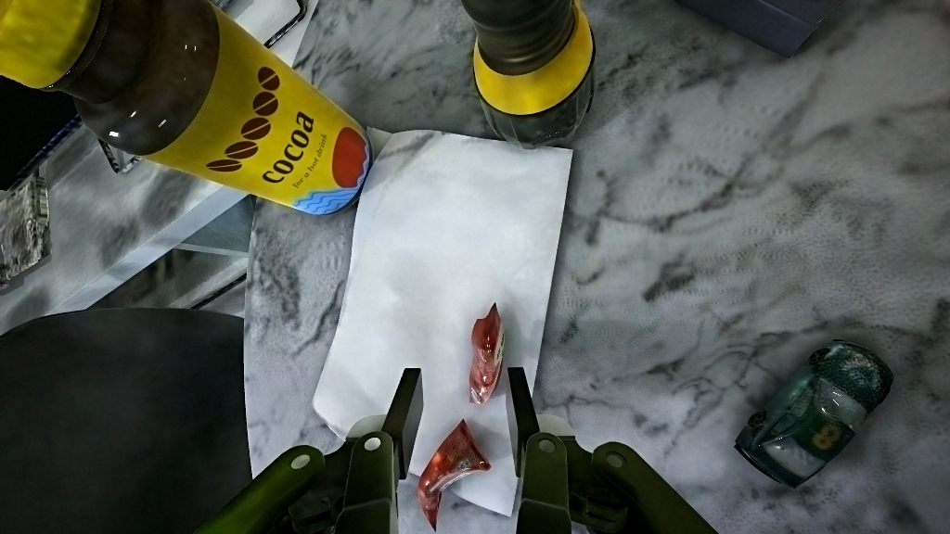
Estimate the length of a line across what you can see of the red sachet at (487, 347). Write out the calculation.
Physical span ≈ 5.0 cm
Opposite edges: (485, 402), (489, 311)
Span in pixels = sqrt((489 - 485)^2 + (402 - 311)^2) = 91 px
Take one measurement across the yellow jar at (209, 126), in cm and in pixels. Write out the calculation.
Physical span ≈ 7.6 cm
Opposite edges: (178, 170), (267, 48)
Span in pixels = sqrt((267 - 178)^2 + (170 - 48)^2) = 151 px
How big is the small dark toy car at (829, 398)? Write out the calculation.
Physical span ≈ 7.2 cm
Opposite edges: (759, 470), (875, 353)
Span in pixels = sqrt((875 - 759)^2 + (470 - 353)^2) = 165 px
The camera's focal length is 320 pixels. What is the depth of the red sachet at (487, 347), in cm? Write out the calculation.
Distance from the camera = focal length * physical span / span in pixels = 320 * 5.0 / 91 = 17.6 cm
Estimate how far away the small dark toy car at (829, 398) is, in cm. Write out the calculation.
Distance from the camera = focal length * physical span / span in pixels = 320 * 7.2 / 165 = 14.0 cm
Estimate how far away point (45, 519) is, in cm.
32.4
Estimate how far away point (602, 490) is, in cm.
8.7
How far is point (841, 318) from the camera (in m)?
0.152
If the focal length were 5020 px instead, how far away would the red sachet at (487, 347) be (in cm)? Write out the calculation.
Distance from the camera = focal length * physical span / span in pixels = 5020 * 5.0 / 91 = 275.8 cm
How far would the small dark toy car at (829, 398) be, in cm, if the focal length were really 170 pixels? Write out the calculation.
Distance from the camera = focal length * physical span / span in pixels = 170 * 7.2 / 165 = 7.4 cm
